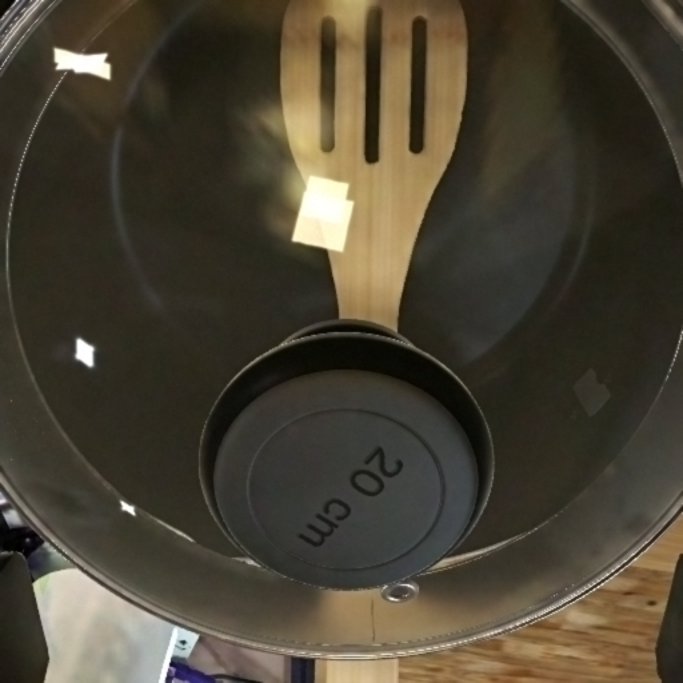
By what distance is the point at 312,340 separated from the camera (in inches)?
3.70

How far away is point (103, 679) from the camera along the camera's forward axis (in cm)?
47.4

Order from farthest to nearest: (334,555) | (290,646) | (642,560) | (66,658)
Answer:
(642,560), (66,658), (290,646), (334,555)

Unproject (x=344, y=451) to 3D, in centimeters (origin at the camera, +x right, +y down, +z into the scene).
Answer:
(0.1, 1.8, 9.5)

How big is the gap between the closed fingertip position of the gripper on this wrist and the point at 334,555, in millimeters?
12

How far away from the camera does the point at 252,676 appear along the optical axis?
66.8 cm

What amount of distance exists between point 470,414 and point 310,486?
1.13 inches

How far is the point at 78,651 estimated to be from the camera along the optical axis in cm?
47.8

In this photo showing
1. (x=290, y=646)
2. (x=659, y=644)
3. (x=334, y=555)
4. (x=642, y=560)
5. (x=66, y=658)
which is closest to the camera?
(x=659, y=644)

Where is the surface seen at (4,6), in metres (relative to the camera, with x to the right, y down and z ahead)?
(-0.123, -0.123, 0.217)

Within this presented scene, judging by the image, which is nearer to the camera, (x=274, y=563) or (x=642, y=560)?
(x=274, y=563)

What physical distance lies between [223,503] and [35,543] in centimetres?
54.2

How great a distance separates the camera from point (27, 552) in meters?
0.546

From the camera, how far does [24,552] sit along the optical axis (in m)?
0.545

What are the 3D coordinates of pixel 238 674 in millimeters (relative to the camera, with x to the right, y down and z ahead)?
(-116, 375, 665)

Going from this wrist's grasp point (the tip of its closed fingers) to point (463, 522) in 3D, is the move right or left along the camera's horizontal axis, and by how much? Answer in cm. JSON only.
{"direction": "right", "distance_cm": 1.9}

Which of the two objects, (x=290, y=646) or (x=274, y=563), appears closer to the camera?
(x=274, y=563)

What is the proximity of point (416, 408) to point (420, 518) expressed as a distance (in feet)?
0.068

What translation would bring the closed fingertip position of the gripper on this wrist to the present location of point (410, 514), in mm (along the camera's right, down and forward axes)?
(10, -2, 7)

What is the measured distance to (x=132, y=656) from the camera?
50.1cm

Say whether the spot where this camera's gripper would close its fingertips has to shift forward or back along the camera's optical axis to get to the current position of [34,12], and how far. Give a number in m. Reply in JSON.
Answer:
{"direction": "forward", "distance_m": 0.024}

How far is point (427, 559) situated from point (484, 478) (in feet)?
0.060

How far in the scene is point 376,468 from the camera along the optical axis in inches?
3.77

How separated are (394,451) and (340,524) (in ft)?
0.055

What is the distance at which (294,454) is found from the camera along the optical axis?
0.312ft

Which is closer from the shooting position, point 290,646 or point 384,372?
point 384,372
